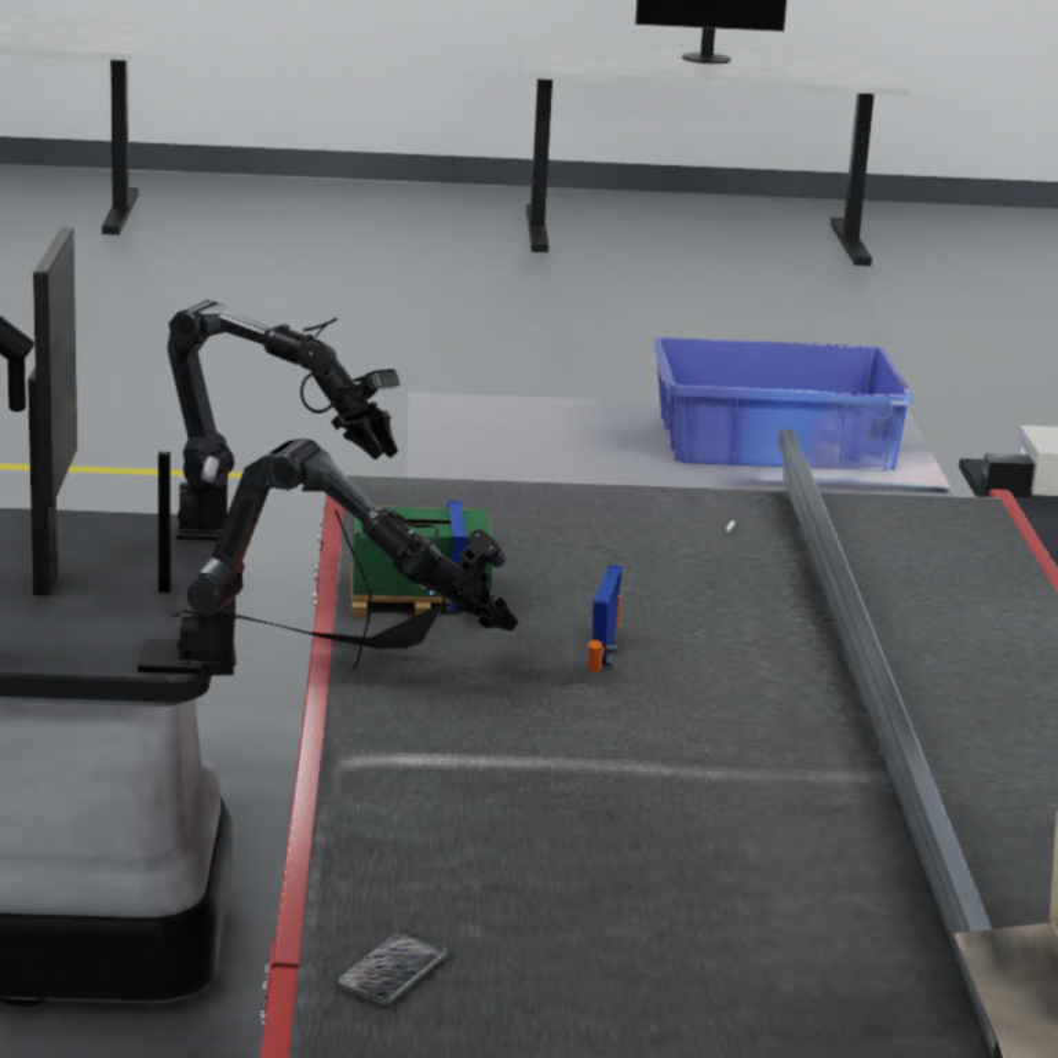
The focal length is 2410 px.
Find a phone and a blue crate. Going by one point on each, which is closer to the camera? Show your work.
Phone: pixel (411, 953), depth ≈ 319.4 cm
Blue crate: pixel (734, 397), depth ≈ 518.3 cm
Comparison: 319.4 < 518.3
Closer to the camera: phone
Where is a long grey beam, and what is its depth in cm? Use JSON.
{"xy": [908, 756], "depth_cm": 366.1}
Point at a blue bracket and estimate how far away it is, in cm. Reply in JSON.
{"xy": [610, 617], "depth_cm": 417.0}
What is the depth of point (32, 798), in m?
4.278
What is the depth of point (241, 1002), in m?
4.505
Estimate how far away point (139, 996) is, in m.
4.359
